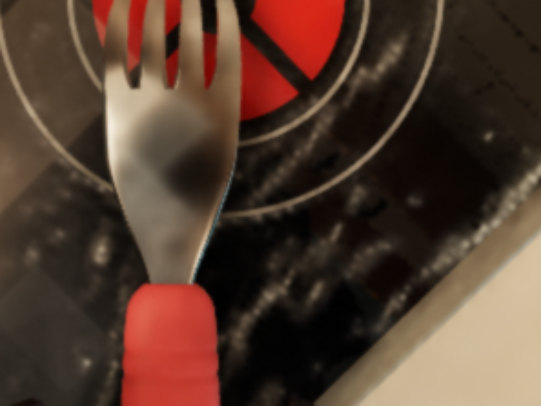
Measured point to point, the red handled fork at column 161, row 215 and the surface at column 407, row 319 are six centimetres apart.
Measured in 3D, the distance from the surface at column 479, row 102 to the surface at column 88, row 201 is eight centimetres.
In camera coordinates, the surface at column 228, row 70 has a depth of ten centimetres.
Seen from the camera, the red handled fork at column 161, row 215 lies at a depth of ten centimetres.
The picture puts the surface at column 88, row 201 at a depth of eleven centimetres.
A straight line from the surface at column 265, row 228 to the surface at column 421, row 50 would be five centimetres long.
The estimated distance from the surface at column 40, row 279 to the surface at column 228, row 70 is six centimetres.
